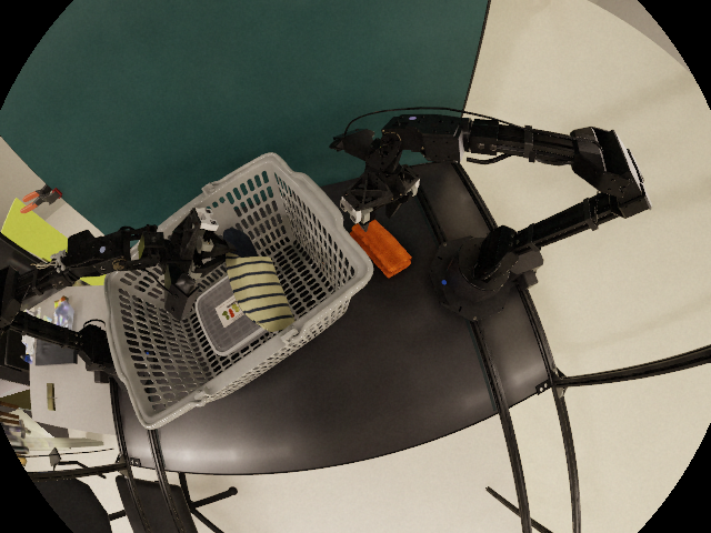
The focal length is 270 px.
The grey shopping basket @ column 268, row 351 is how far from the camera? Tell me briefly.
Its depth is about 324 millimetres.
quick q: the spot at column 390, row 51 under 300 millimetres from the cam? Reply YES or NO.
NO
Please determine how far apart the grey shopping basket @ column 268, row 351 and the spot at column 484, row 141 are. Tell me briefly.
Roughly 376 millimetres in a straight line.
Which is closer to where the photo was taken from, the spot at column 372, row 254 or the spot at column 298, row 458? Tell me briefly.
The spot at column 298, row 458 is closer to the camera.
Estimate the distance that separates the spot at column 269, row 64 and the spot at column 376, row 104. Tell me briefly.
Straight line: 268 millimetres.
